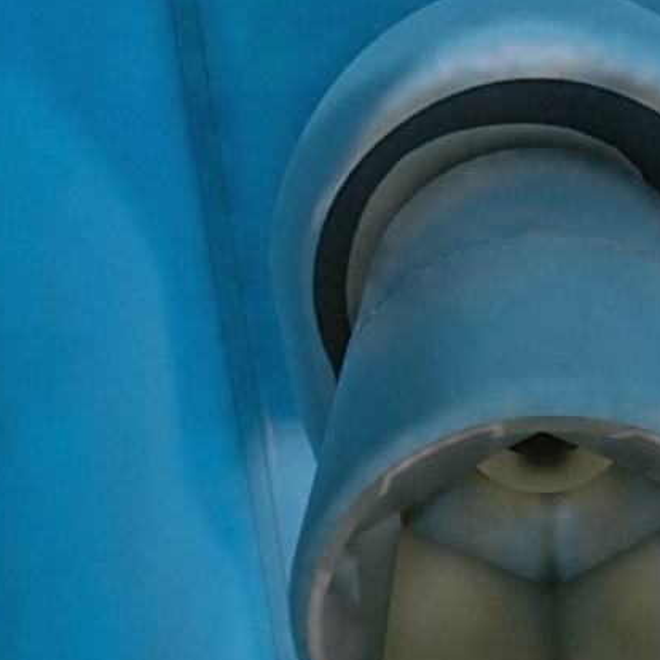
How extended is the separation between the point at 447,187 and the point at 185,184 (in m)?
0.05

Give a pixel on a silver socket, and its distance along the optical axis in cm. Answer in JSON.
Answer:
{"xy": [584, 611], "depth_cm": 5.3}

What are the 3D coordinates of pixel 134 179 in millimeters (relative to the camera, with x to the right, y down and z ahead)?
(-13, -11, 94)

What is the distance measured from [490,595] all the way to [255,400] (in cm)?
7.0

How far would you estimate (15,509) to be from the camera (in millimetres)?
72

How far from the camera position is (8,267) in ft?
0.23

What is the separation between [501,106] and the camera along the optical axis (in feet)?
0.20

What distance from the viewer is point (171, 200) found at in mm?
103

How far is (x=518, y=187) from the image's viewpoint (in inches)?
2.19

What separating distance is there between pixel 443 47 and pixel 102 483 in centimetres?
3.8

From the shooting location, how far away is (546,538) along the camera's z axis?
5.6 centimetres

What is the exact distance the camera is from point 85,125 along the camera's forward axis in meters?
0.08

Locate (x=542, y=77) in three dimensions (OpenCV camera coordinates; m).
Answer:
(0.010, -0.012, 0.061)

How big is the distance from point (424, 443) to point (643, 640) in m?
0.01

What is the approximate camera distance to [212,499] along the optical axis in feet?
0.37
